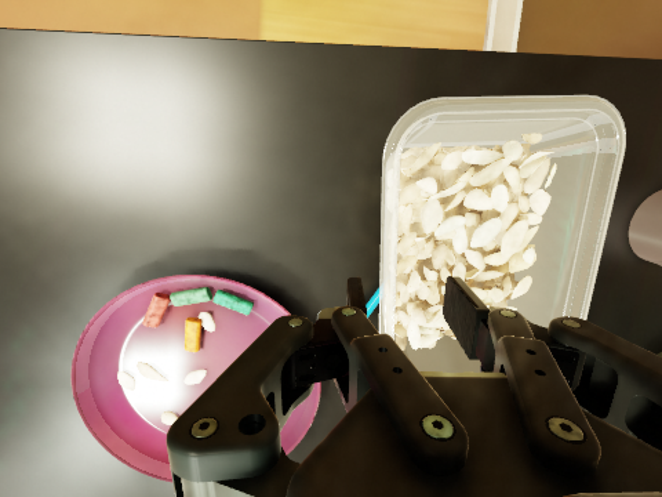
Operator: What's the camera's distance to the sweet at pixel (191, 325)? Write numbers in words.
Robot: two hundred sixty-two millimetres
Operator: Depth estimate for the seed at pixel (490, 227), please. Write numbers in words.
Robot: two hundred twenty-eight millimetres
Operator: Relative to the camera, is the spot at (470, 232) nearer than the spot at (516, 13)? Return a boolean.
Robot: true
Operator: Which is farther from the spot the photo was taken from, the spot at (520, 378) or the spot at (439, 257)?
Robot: the spot at (439, 257)
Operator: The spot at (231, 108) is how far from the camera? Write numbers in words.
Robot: two hundred thirty-eight millimetres
